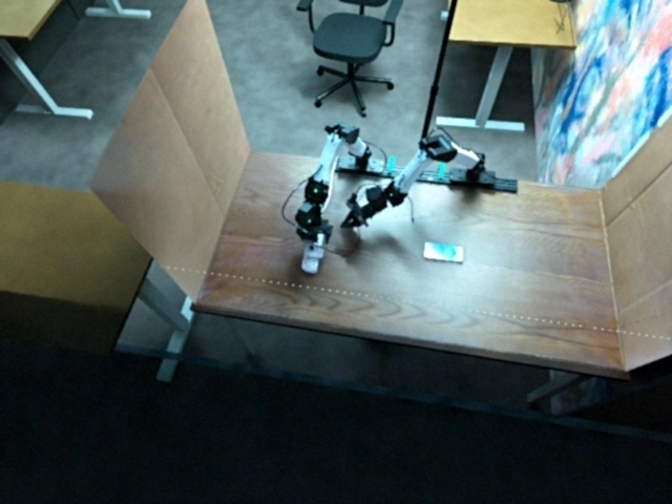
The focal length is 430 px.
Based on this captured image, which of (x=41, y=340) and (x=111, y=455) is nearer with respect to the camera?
(x=41, y=340)

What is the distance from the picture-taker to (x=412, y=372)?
2.301 m

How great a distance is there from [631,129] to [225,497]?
2.451 m

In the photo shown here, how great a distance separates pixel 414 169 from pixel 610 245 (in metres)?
0.880

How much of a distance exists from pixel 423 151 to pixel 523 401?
1.449 metres

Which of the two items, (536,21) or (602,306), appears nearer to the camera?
(602,306)

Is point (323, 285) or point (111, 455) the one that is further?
point (111, 455)

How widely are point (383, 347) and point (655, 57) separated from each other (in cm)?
176.8

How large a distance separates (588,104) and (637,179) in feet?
2.651

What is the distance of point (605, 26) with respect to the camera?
7.132 feet

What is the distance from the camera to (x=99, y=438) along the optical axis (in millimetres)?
2204

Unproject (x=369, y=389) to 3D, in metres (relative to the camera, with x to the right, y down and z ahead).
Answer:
(0.171, 0.710, 2.219)

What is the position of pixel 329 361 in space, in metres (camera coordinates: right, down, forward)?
(-0.037, 0.601, 2.347)

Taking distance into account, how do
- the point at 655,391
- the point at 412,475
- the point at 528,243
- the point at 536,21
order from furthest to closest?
the point at 536,21, the point at 655,391, the point at 412,475, the point at 528,243

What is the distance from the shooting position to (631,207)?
1645 millimetres

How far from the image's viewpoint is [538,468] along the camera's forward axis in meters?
2.054

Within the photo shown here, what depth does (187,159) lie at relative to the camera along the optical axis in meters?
1.502

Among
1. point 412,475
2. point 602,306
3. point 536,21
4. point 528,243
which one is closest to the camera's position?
point 602,306

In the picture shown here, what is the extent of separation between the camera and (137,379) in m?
2.343

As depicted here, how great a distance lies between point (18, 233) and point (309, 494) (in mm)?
1804

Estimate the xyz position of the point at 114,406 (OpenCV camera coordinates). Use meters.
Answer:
(-1.175, 0.824, 2.277)

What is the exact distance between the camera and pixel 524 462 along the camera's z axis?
6.791ft

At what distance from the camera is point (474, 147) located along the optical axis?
10.007 ft
